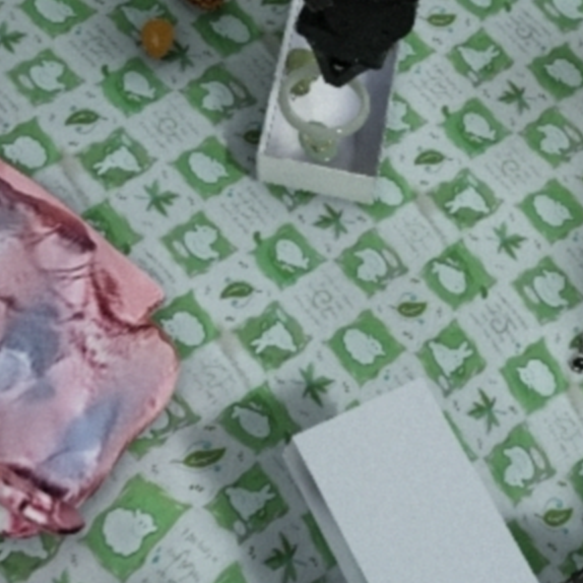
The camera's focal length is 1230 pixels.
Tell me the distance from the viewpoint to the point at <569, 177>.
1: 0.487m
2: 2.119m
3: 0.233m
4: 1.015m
4
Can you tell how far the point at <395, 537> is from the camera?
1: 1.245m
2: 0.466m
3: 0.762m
3
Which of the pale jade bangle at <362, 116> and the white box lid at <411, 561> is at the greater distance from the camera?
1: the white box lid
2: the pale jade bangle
2
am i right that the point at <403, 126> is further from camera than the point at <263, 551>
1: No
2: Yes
2
